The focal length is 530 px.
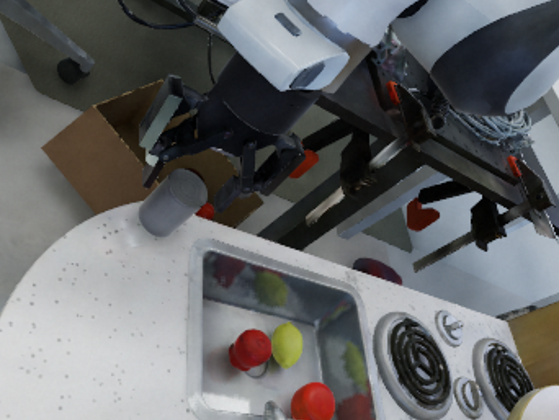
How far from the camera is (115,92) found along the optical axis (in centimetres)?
135.9

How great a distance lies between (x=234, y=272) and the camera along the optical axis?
0.583 metres

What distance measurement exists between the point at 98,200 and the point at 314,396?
67.0 centimetres

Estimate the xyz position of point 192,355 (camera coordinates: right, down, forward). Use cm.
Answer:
(-8.0, 13.1, 47.6)

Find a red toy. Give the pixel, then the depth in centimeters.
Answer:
(249,352), 55.2 centimeters

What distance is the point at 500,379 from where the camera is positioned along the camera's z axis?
2.511 ft

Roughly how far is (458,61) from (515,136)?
0.496 metres

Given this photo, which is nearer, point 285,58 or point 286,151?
point 285,58

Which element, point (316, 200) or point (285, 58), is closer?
point (285, 58)

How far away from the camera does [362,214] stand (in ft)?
5.335

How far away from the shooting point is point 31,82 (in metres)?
1.203

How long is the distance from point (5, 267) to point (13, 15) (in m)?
0.558

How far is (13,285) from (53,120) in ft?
1.380

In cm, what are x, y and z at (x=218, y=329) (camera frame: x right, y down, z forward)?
(-7.0, 13.3, 59.2)

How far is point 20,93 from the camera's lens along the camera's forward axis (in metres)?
1.167

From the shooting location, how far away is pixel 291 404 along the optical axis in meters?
0.597

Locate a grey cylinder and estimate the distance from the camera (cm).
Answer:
(172,196), 47.4 cm

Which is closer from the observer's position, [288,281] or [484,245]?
[288,281]

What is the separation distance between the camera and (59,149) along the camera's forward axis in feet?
3.477
